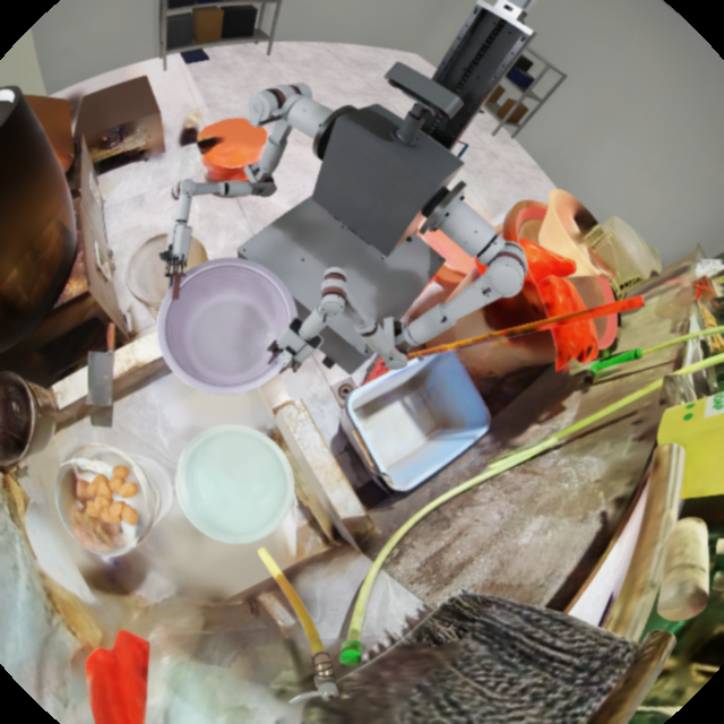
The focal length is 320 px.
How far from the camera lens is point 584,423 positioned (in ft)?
2.35

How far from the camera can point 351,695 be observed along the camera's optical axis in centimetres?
24.0

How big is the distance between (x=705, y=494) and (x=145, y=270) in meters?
1.59

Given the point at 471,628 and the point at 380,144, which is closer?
the point at 471,628

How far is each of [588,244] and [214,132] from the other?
5.603 ft

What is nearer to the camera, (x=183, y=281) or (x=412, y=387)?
(x=183, y=281)

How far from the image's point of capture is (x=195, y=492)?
717 millimetres

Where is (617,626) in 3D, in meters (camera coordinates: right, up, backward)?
(0.330, -0.342, -0.224)

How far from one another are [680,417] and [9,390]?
177.6 cm

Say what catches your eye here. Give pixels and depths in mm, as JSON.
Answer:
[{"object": "blue plastic tub", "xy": [378, 421], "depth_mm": 1335}, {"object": "long thin pole", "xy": [565, 318], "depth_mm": 663}, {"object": "orange hose", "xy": [263, 552], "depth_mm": 551}, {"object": "pale green bucket", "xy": [233, 494], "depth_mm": 749}, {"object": "translucent whitish bucket", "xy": [94, 502], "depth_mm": 599}]

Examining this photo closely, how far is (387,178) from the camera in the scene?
62.4 centimetres

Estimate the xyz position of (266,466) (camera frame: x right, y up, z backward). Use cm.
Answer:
(-25.1, -27.5, -79.9)

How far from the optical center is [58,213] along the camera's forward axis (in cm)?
51.3

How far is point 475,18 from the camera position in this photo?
38.5cm

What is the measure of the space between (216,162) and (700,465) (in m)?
1.87

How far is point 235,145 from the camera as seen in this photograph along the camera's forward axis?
46.74 inches

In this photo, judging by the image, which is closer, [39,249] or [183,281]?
[39,249]

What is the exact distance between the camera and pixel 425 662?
0.27m
